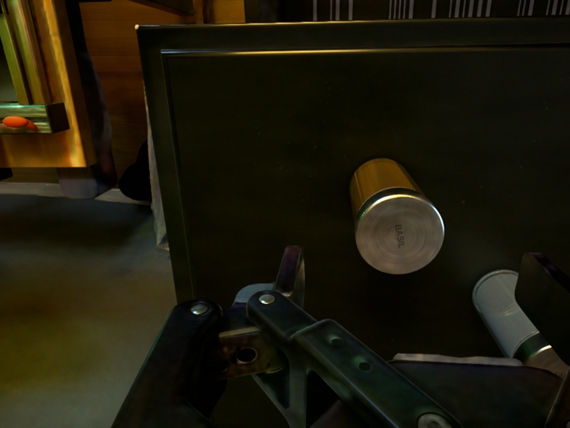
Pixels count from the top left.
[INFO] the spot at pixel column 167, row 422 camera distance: 74 mm
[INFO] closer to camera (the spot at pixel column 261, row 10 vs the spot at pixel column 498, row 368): the spot at pixel column 498, row 368
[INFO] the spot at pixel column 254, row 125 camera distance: 277 mm
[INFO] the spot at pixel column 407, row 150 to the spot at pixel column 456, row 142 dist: 33 mm
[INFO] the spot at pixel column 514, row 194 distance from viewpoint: 273 mm
